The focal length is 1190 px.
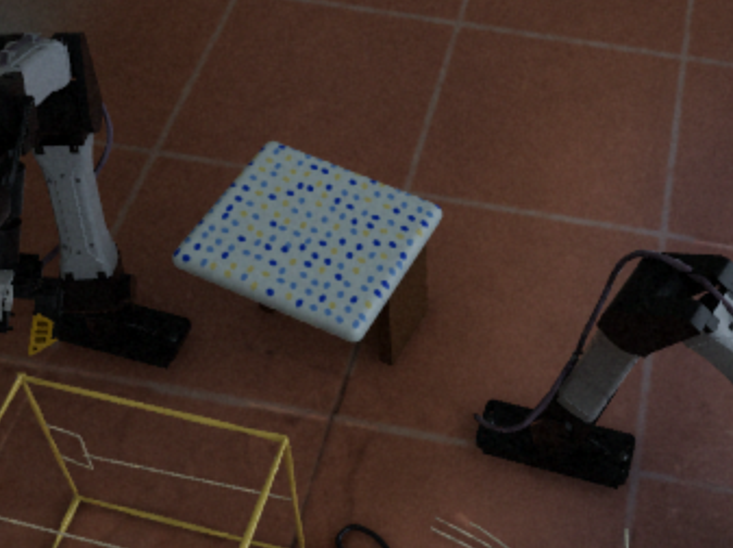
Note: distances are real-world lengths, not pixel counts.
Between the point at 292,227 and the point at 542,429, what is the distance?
15.45 inches

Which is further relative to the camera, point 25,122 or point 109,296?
point 109,296

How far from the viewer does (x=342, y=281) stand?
1.438m

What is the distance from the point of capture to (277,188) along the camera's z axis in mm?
1532

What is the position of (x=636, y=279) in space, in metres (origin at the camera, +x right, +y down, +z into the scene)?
(0.275, 0.007, 1.203)

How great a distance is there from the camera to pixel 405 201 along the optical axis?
4.947 ft

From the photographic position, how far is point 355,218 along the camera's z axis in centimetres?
149.5

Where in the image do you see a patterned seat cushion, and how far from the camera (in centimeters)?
[342, 220], 149.4 centimeters

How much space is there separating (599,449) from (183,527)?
517mm

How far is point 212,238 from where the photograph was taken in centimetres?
148.8

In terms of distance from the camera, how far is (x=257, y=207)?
1514 millimetres

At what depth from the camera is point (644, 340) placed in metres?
1.182

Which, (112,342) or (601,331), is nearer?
(601,331)

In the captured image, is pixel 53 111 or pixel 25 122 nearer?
pixel 25 122

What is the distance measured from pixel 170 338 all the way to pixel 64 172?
30.5 centimetres

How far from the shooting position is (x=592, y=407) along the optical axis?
4.498 feet

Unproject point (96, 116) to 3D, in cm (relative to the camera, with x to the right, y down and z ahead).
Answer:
(-31.0, -18.4, 143.2)

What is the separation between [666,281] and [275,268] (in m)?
0.487
